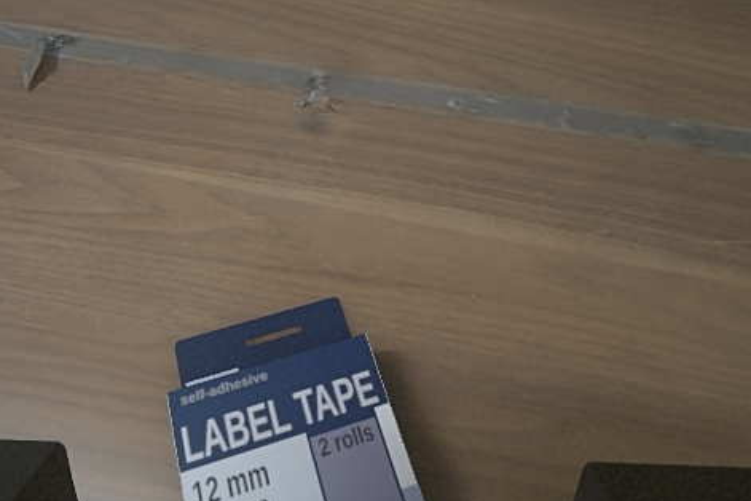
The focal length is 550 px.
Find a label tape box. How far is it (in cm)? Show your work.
Position in the image: (290, 399)
Endpoints: (182, 485), (396, 424)
Apparent size = √((396 - 182)² + (485 - 424)²) = 223 px
Actual size ≈ 7.7 cm
Depth = focal length × actual size / apparent size = 550 × 7.7 / 223 = 19.0 cm
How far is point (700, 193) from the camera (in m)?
0.291
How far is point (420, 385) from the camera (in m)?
0.239
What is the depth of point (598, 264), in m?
0.269
